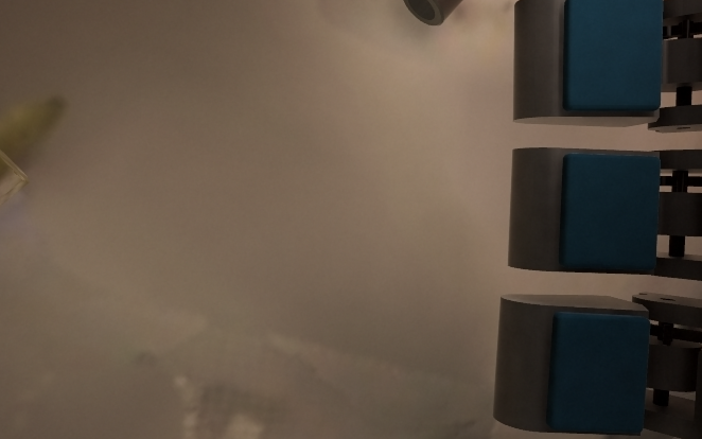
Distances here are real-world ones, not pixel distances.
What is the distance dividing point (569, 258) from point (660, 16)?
0.162 ft

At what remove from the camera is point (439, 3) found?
0.132m

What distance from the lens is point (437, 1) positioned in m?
0.132

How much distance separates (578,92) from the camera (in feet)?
0.379

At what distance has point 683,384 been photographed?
122 millimetres

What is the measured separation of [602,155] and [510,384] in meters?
0.048

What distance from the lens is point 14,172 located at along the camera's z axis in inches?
4.38

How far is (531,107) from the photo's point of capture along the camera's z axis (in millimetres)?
120

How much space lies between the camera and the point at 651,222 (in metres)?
0.116

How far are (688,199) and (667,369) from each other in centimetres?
3.5

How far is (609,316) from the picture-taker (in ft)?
0.374

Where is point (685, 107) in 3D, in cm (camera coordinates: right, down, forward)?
(6.8, -2.3, 12.2)

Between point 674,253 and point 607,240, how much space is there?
0.079ft

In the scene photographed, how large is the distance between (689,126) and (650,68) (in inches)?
0.77

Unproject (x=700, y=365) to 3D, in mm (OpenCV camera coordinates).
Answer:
(68, 28, 118)

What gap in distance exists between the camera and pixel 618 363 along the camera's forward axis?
0.373 feet

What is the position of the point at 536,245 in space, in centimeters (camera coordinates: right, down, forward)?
(3.6, 0.5, 11.9)
